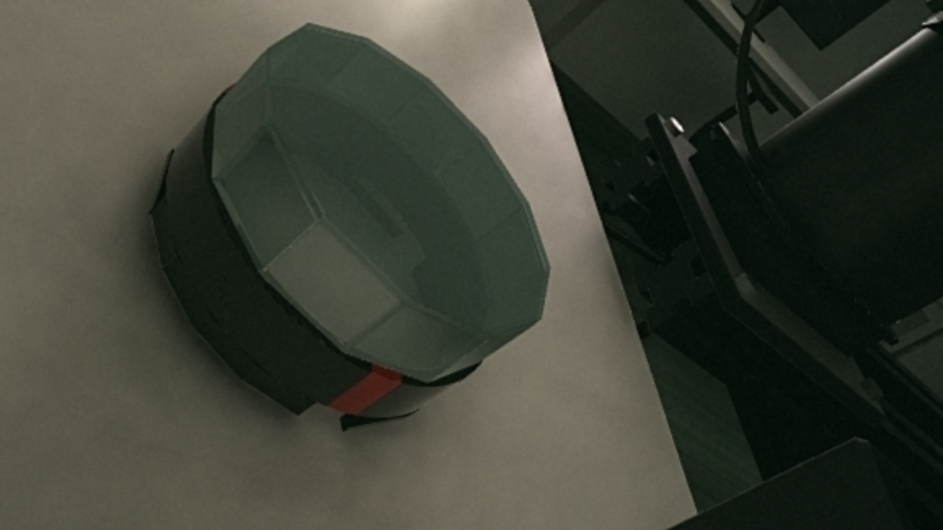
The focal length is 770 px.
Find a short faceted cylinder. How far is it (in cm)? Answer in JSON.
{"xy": [292, 183], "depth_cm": 14.3}
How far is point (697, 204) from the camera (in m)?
0.318
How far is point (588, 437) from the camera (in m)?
0.245
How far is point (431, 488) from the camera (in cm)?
18.1
